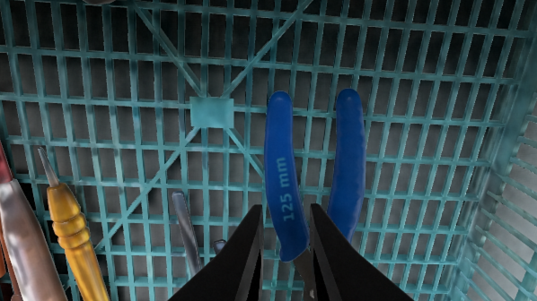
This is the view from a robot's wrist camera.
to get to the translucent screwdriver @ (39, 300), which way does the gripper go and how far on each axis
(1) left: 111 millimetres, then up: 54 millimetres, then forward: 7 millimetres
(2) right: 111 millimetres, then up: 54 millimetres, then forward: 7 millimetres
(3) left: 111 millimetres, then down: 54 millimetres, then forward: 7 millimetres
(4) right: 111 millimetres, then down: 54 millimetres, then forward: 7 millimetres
3

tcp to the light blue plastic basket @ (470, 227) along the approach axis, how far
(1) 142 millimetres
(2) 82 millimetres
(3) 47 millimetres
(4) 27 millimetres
4

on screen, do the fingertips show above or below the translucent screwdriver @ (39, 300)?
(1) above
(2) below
1

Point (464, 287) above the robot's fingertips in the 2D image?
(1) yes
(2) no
2

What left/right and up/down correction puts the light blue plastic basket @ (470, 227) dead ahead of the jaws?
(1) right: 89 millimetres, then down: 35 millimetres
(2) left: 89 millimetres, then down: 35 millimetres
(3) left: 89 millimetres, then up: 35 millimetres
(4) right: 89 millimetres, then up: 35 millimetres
1

